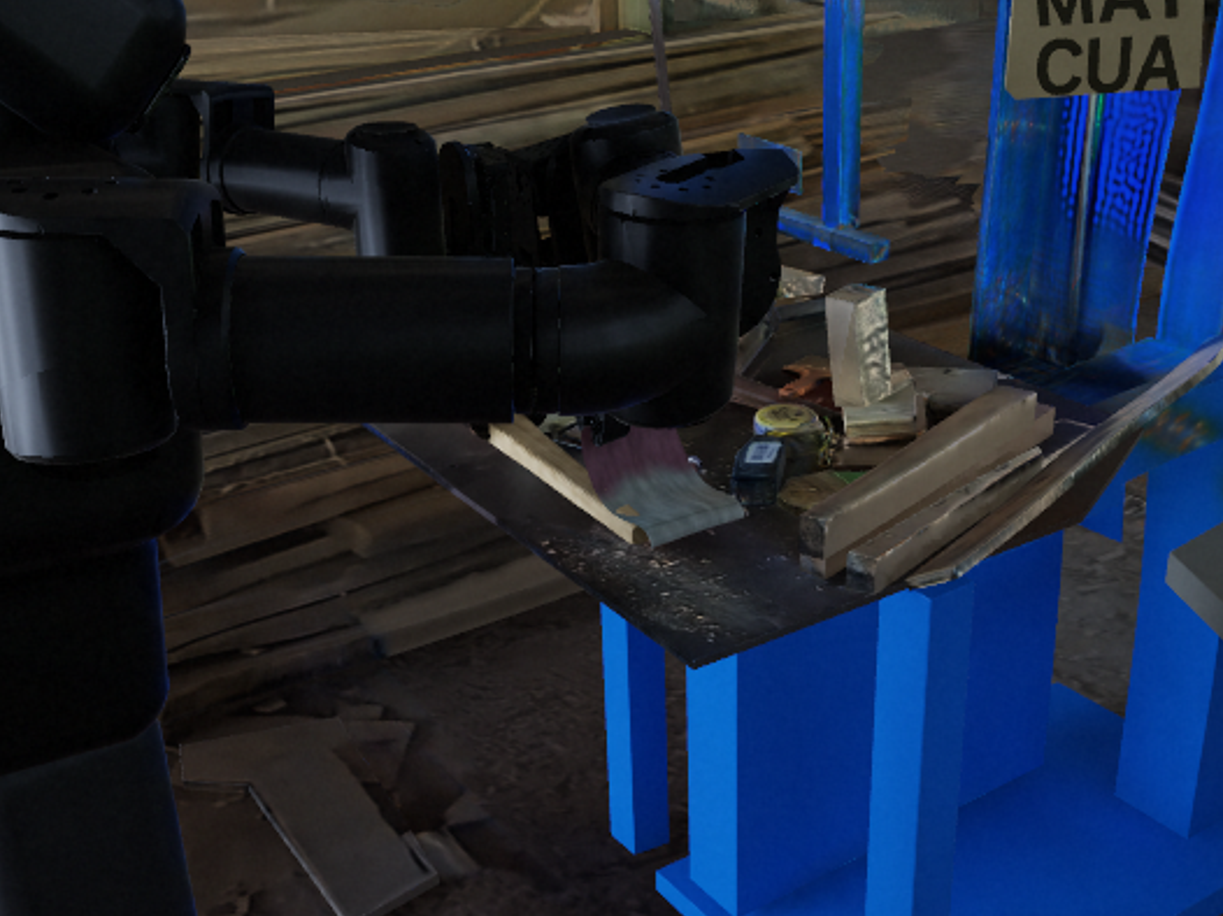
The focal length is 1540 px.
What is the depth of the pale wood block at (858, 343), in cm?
151.5
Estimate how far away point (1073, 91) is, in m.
1.470
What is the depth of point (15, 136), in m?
0.913
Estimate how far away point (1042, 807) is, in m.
2.149
